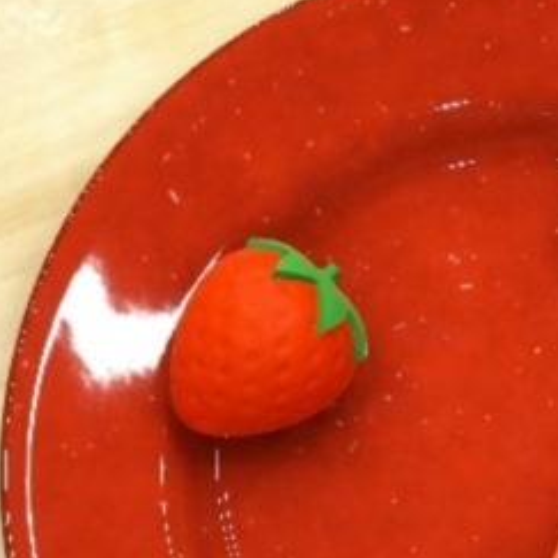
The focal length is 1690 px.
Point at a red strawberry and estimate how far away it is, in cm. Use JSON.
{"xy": [244, 320], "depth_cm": 38.1}
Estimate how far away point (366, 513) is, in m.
0.411
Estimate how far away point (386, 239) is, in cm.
43.2
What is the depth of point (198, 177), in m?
0.420
